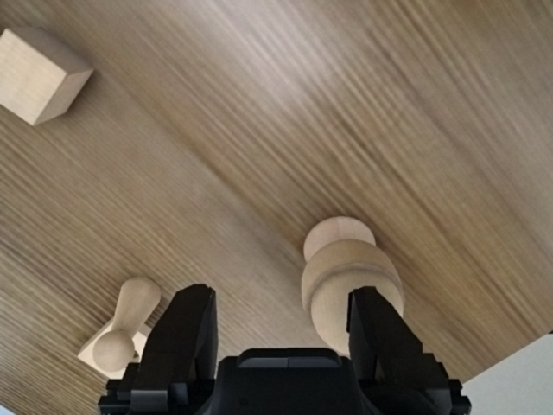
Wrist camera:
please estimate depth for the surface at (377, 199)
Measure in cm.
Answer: 24.7 cm.
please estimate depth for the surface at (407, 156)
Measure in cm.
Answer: 23.6 cm.
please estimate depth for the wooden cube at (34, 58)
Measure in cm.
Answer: 18.7 cm.
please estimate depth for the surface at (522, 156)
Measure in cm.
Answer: 23.7 cm.
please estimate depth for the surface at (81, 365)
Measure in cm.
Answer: 29.4 cm.
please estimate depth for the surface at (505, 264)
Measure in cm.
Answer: 26.5 cm.
